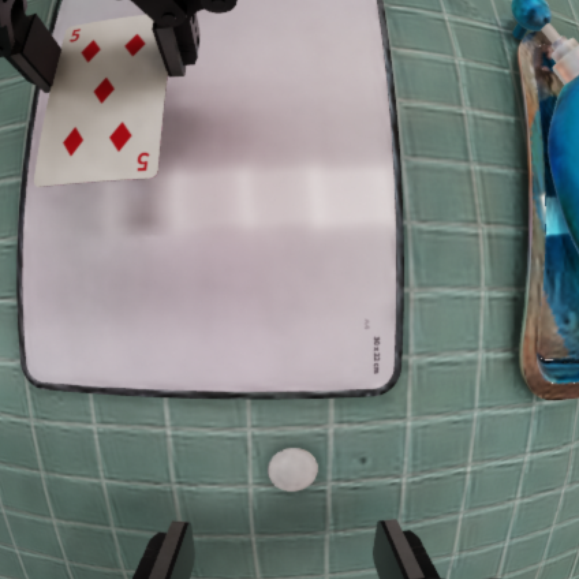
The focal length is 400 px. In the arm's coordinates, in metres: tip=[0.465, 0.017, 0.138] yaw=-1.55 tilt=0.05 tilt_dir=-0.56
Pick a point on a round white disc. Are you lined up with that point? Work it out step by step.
Round white disc: at (288, 463)
Going straight down, the gripper lands at: (277, 457)
Gap right in the picture ≈ 0.006 m
Gap up in the picture ≈ -0.004 m
Picture right, in the arm's axes = (cos(yaw), sin(yaw)) = (cos(-1.55), sin(-1.55)) = (0.021, -1.000)
Picture up, in the arm's axes = (-sin(yaw), cos(yaw)) = (1.000, 0.021)
Move = gap right * picture right + gap up * picture up = 0.006 * (0.021, -1.000) + (-0.004) * (1.000, 0.021) = (-0.004, -0.006) m
Target = tip + move = (0.465, 0.017) + (-0.004, -0.006) = (0.461, 0.011) m
Distance to move = sqrt((-0.004)^2 + (-0.006)^2) = 0.007 m
Lined up (within 0.02 m)? 0.007 < 0.02, so yes
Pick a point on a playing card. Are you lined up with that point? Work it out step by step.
Playing card: at (105, 67)
Going straight down, the gripper lands at: (277, 457)
Gap right in the picture ≈ -0.079 m
Gap up in the picture ≈ 0.196 m
Picture right, in the arm's axes = (cos(yaw), sin(yaw)) = (cos(-1.55), sin(-1.55)) = (0.021, -1.000)
Picture up, in the arm's axes = (-sin(yaw), cos(yaw)) = (1.000, 0.021)
Move = gap right * picture right + gap up * picture up = -0.079 * (0.021, -1.000) + 0.196 * (1.000, 0.021) = (0.194, 0.083) m
Target = tip + move = (0.465, 0.017) + (0.194, 0.083) = (0.659, 0.100) m
Distance to move = sqrt(0.194^2 + 0.083^2) = 0.211 m
Lined up (within 0.02 m)? 0.211 >= 0.02, so no
